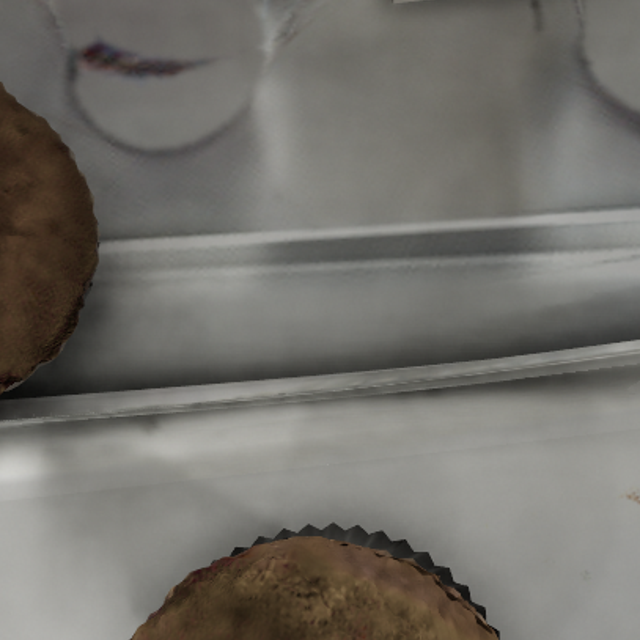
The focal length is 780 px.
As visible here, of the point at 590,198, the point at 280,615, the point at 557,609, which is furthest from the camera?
the point at 590,198

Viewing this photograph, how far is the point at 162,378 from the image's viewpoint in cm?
18.9

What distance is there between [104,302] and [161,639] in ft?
0.294

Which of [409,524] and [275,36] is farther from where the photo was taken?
[275,36]

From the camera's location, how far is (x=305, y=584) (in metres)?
0.130

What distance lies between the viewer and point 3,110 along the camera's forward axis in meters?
0.156

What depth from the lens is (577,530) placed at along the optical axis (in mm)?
181

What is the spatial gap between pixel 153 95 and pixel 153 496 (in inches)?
4.11

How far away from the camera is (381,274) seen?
197mm

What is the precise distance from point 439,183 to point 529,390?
0.190 feet

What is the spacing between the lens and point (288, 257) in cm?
19.8

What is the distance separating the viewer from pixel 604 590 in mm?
178

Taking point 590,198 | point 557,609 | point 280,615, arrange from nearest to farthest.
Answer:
1. point 280,615
2. point 557,609
3. point 590,198

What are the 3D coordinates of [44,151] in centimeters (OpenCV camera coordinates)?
(-5.5, -3.4, 15.5)

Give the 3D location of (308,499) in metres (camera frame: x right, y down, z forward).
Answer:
(-0.003, 0.041, 0.180)

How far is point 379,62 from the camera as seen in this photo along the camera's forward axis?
21.2 cm

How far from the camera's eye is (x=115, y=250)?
0.196m

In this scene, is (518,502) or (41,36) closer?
(518,502)

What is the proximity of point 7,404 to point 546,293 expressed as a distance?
0.430ft

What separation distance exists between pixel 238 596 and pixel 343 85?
0.136 metres

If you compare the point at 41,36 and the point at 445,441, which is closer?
the point at 445,441

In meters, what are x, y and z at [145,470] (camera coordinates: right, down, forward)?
(-0.040, 0.035, 0.181)
